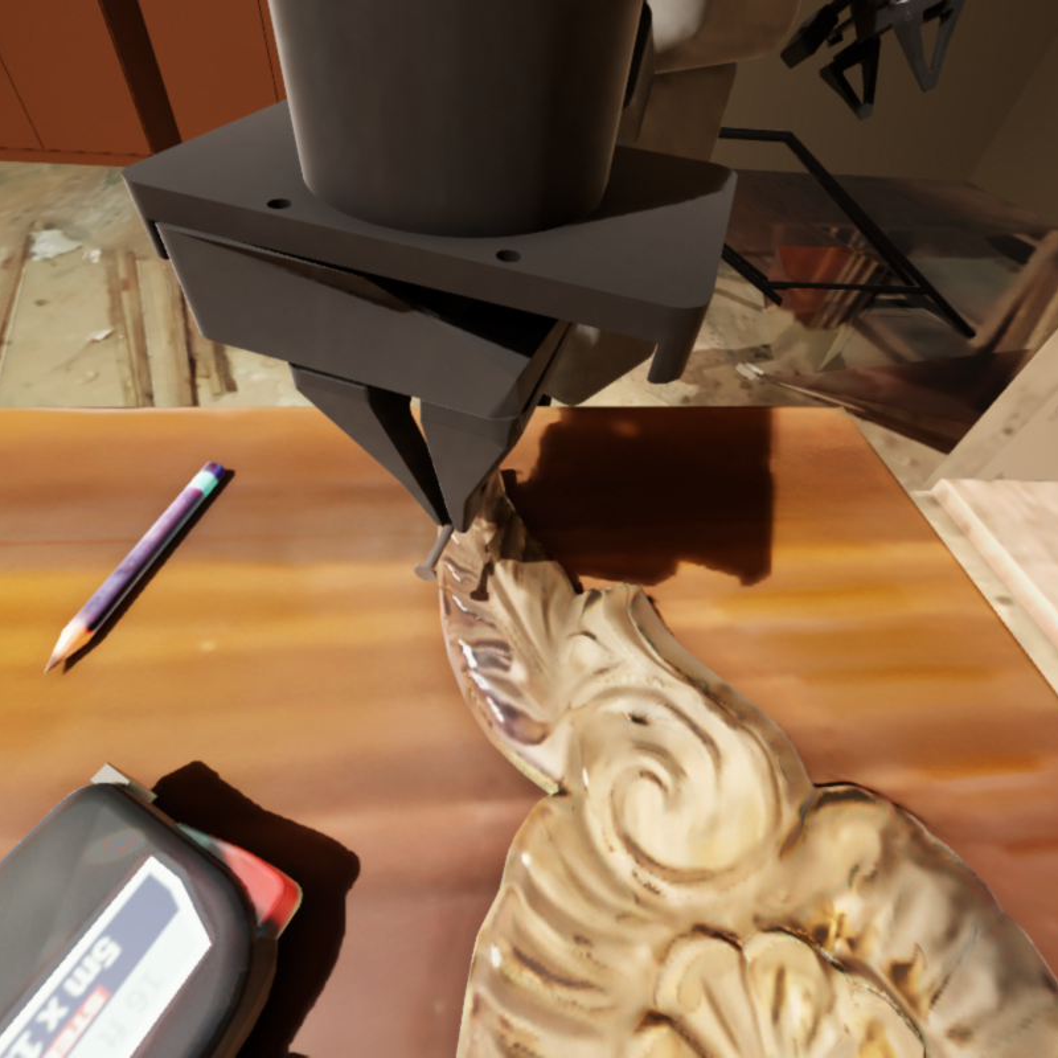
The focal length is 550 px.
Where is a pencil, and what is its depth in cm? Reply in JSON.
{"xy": [110, 589], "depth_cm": 19.5}
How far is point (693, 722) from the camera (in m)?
0.170
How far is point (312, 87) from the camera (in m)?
0.078
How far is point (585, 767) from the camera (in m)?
0.159
